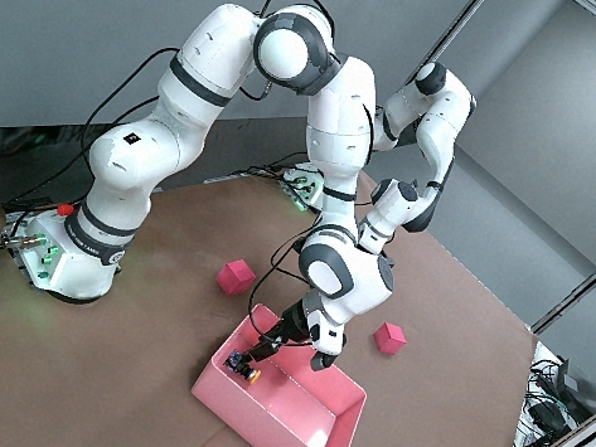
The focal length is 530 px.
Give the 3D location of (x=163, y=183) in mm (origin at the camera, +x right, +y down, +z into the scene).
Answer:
(-660, -201, 2632)

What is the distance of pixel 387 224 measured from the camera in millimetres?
1409

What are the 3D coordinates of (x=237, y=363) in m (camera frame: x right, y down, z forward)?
(-0.128, 0.297, 1.161)

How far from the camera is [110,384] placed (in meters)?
0.99

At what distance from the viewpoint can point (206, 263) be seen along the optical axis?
139.3 centimetres

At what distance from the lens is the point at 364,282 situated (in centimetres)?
95.9

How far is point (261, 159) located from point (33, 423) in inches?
100.92

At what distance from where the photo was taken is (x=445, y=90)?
152.6cm

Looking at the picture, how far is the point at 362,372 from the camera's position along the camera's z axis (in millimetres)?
1441

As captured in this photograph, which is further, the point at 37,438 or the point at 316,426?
the point at 316,426

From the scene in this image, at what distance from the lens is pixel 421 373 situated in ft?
5.25

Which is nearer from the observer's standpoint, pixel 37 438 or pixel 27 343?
pixel 37 438

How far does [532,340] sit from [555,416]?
1.644ft

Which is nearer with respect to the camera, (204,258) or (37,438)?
(37,438)

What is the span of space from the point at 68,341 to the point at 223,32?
2.066ft

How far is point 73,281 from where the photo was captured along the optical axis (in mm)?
1040

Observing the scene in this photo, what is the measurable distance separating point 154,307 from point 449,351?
1048 mm

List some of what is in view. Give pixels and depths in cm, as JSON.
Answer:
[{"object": "pink cube", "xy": [227, 277], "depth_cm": 134.5}]
